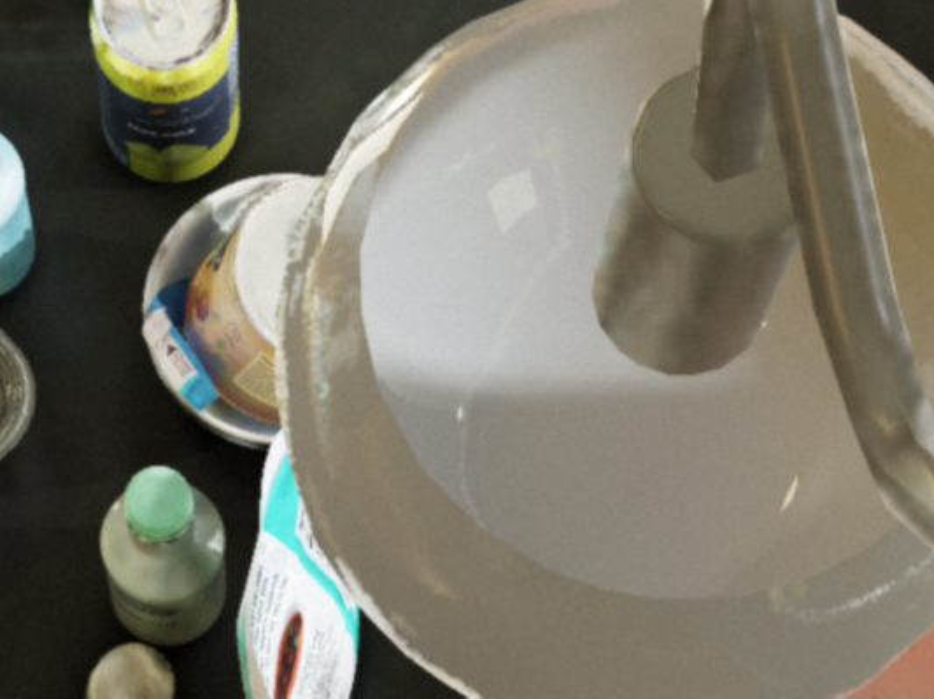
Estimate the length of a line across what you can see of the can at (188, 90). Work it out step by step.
True span ~ 5.7 cm
Edges: (98, 90), (237, 90)
Span in pixels = 237 - 98 = 139 px
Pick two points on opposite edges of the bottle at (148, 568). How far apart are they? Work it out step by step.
True span ~ 4.6 cm
Edges: (107, 574), (223, 559)
Span in pixels = sqrt((223 - 107)**2 + (574 - 559)**2) = 117 px
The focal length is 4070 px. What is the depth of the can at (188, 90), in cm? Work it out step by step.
Depth = focal length * true span / span in pixels = 4070 * 5.7 / 139 = 166.9 cm
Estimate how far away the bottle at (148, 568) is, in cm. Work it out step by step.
Depth = focal length * true span / span in pixels = 4070 * 4.6 / 117 = 160.0 cm
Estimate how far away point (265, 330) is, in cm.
160.2
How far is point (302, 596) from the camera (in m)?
1.548
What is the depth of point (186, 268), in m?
1.678
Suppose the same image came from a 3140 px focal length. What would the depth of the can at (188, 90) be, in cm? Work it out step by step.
Depth = focal length * true span / span in pixels = 3140 * 5.7 / 139 = 128.8 cm
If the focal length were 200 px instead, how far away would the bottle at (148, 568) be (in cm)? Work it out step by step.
Depth = focal length * true span / span in pixels = 200 * 4.6 / 117 = 7.9 cm
